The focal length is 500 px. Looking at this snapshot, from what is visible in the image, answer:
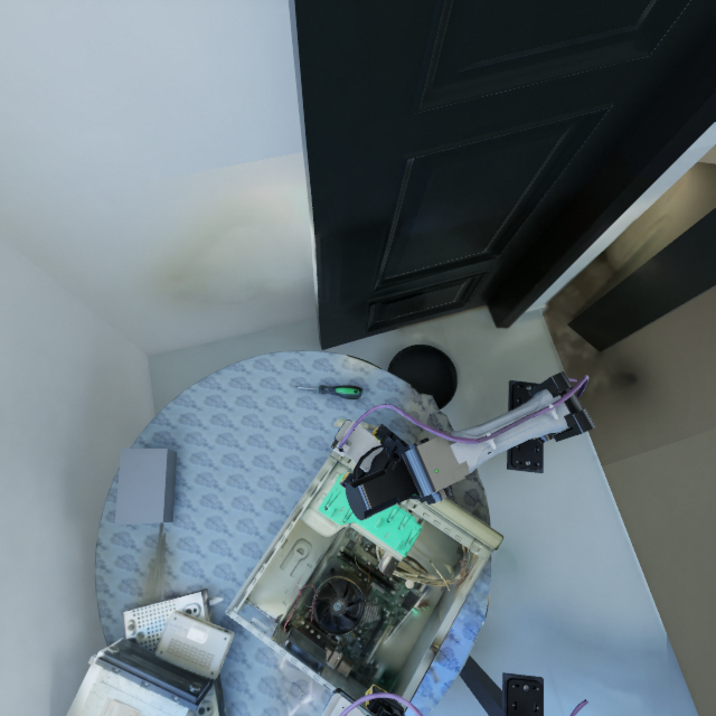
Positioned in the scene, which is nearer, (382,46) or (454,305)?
(382,46)

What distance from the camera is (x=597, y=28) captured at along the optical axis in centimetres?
70.9

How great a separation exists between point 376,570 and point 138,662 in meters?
0.472

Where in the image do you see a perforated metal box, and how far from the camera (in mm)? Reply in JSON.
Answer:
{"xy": [151, 628], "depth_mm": 996}

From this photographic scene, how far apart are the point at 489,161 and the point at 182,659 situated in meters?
1.115

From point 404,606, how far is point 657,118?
1.084 metres

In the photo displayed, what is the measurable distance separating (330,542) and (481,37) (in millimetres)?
944

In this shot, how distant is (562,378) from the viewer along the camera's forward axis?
0.732m

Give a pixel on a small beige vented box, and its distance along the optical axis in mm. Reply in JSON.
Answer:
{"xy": [205, 646], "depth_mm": 968}

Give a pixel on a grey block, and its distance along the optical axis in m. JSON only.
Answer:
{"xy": [148, 465], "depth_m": 1.053}

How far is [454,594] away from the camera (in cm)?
98.7

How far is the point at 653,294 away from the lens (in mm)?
1537

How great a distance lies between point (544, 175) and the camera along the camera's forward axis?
1.117m

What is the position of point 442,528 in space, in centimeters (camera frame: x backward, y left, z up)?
(-94.8, -15.9, -32.0)

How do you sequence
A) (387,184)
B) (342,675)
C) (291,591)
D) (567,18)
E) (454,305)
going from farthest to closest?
1. (454,305)
2. (291,591)
3. (342,675)
4. (387,184)
5. (567,18)

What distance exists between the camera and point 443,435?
27.78 inches

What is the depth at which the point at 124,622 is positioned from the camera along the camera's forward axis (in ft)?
3.271

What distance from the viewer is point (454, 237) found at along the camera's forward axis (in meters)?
1.284

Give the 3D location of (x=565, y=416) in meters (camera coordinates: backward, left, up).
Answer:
(-0.719, -0.296, -0.084)

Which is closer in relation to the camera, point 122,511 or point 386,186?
point 386,186
